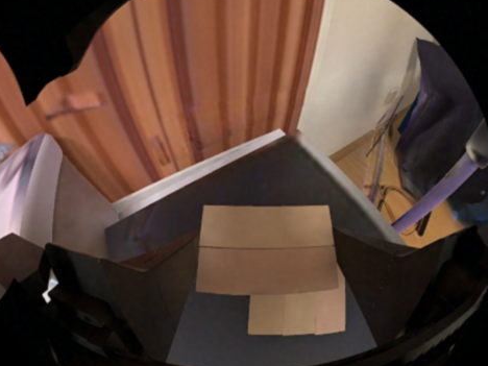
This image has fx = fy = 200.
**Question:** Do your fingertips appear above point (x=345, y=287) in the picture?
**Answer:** Yes

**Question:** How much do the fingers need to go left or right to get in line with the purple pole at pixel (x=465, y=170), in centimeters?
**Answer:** Right: 33.1 centimeters

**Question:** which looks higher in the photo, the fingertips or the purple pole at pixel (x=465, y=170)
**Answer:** The purple pole at pixel (x=465, y=170)

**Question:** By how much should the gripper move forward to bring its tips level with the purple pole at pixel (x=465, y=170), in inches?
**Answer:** Around 2.8 inches

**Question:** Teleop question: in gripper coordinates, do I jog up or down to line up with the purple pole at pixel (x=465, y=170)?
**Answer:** Up

